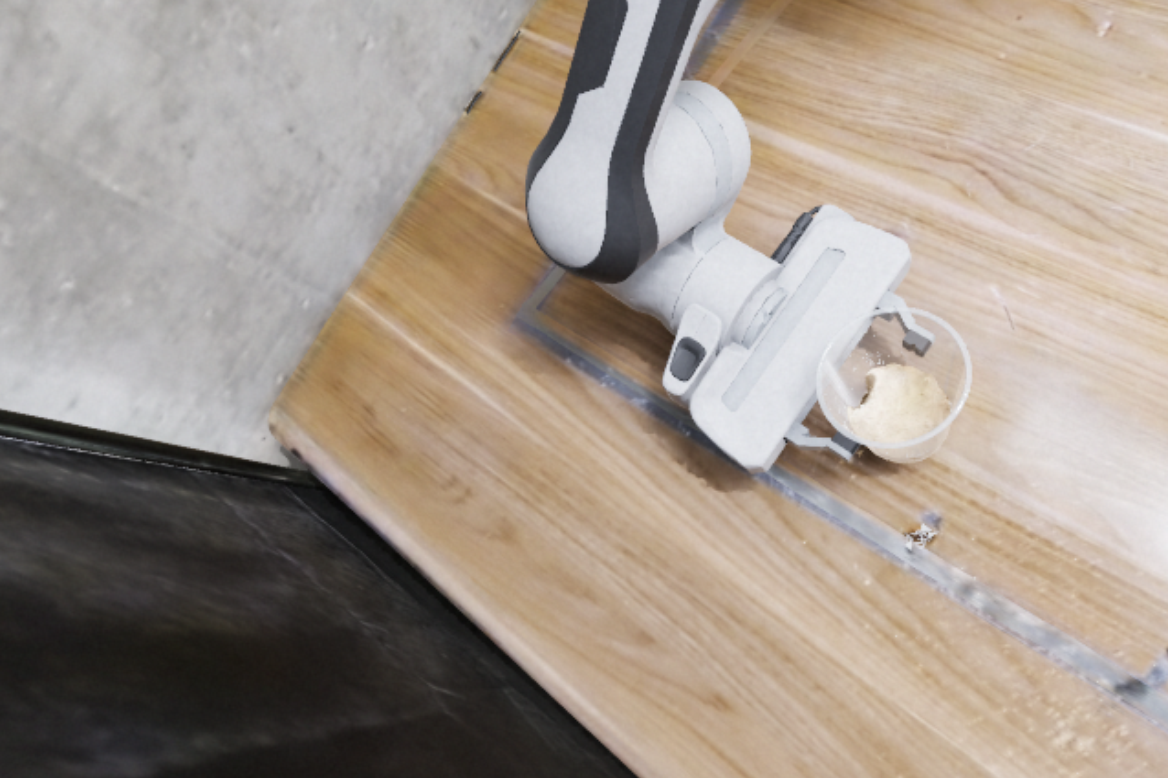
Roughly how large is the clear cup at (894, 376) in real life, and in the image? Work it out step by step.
Physical size ≈ 9.5 cm
Edge pixels: (856, 442), (931, 313)
Size in the image = sqrt((931 - 856)^2 + (442 - 313)^2) = 149 px
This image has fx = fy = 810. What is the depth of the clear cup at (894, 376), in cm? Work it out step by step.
Distance = focal length * physical size / size in the image = 810 * 9.5 / 149 = 51.6 cm
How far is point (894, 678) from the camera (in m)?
0.59
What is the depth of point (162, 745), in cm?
40.0
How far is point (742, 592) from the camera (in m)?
0.65
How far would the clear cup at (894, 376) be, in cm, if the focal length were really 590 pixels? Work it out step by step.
Distance = focal length * physical size / size in the image = 590 * 9.5 / 149 = 37.6 cm
